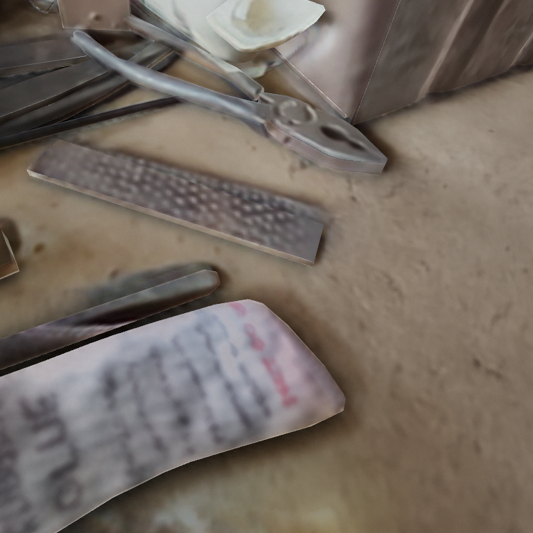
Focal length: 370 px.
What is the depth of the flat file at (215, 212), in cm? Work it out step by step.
Actual size ≈ 15.3 cm
Edges: (40, 156), (317, 245)
Size in the image = sqrt((317 - 40)^2 + (245 - 156)^2) = 291 px
Distance = focal length * actual size / size in the image = 370 * 15.3 / 291 = 19.5 cm
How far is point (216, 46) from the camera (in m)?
0.260
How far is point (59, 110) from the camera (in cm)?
22.0
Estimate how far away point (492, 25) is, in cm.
29.5
